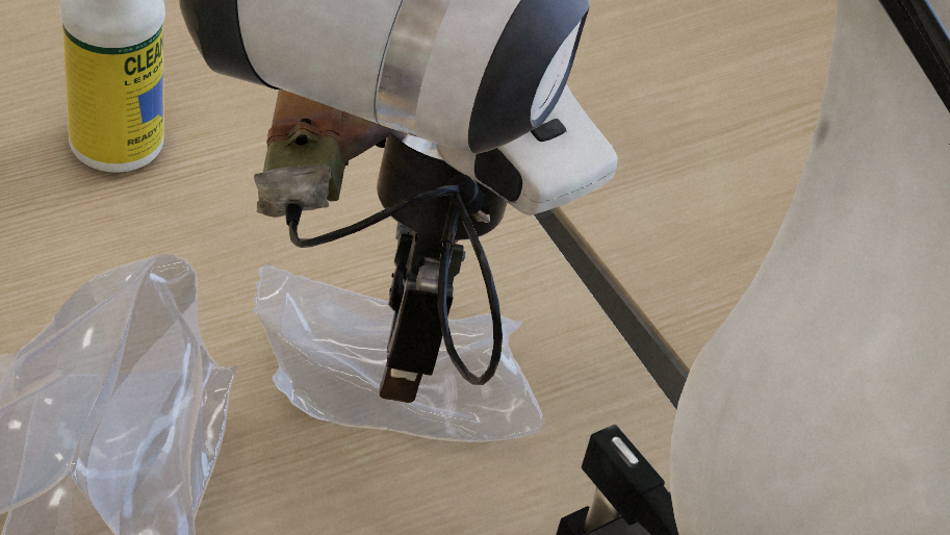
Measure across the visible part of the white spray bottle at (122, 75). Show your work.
True size ≈ 6.5 cm
Edges: (65, 75), (163, 75)
Size in pixels = 163 − 65 = 98 px
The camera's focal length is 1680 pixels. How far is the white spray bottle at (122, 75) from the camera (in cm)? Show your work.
Depth = focal length × true size ÷ size in pixels = 1680 × 6.5 ÷ 98 = 111.4 cm
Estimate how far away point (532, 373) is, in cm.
107.7
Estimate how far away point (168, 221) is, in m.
1.15
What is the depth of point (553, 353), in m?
1.09
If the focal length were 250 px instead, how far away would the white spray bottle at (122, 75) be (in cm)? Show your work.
Depth = focal length × true size ÷ size in pixels = 250 × 6.5 ÷ 98 = 16.6 cm
